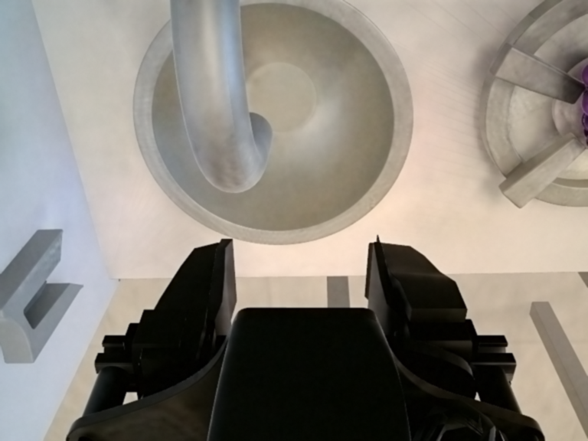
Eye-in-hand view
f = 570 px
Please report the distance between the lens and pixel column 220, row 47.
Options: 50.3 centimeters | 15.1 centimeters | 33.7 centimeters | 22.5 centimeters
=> 15.1 centimeters
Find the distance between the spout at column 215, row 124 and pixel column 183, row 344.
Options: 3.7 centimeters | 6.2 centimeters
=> 6.2 centimeters
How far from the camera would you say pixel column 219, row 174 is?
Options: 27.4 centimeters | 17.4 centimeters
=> 17.4 centimeters
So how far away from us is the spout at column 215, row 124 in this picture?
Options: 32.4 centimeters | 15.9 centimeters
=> 15.9 centimeters
